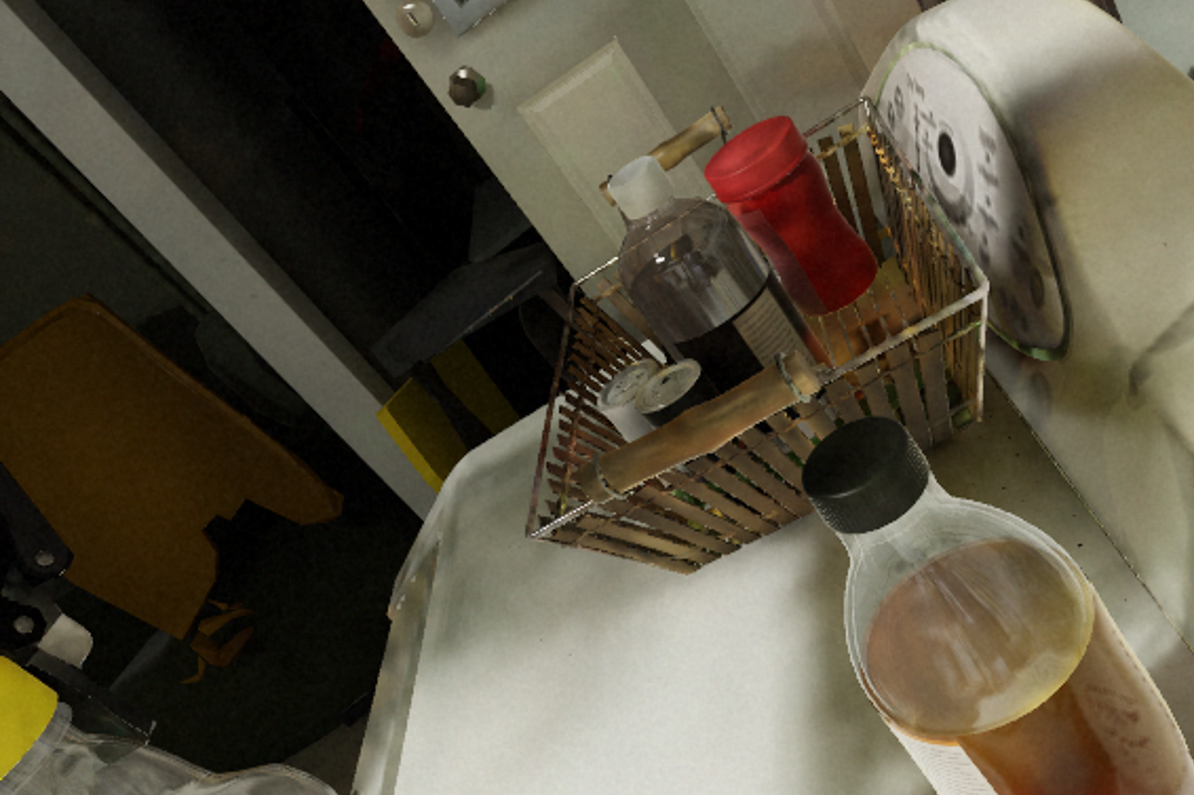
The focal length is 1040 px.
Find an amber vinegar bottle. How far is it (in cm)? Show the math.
Position in the image: (1062, 705)
Edge pixels: (928, 778), (1132, 651)
Apparent size = sqrt((1132 - 928)^2 + (778 - 651)^2) = 240 px
Real size ≈ 6.6 cm
Depth = focal length * real size / apparent size = 1040 * 6.6 / 240 = 28.6 cm
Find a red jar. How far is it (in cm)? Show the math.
Position in the image: (815, 275)
Edge pixels: (772, 265), (843, 218)
Apparent size = sqrt((843 - 772)^2 + (265 - 218)^2) = 85 px
Real size ≈ 5.6 cm
Depth = focal length * real size / apparent size = 1040 * 5.6 / 85 = 68.5 cm
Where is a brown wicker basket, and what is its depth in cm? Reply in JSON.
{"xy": [718, 418], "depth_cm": 41.6}
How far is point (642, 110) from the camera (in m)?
1.920
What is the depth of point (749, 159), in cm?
64.4
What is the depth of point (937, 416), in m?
0.536
